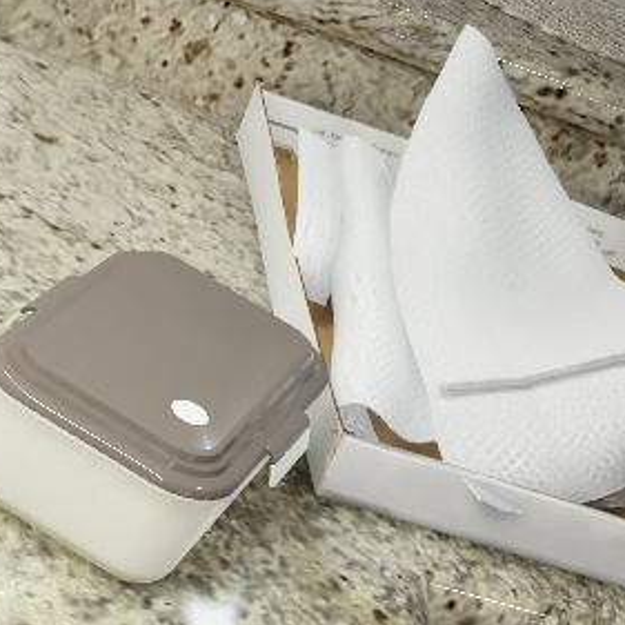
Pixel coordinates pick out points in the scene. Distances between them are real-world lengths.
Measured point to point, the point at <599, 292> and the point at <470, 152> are 0.126 metres apart.
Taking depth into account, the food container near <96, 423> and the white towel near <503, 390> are 0.288 metres apart.
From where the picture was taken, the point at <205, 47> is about 1.388 metres away.
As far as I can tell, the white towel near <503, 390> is 1.104 metres from the camera.
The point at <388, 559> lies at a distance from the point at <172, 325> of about 0.165 metres.
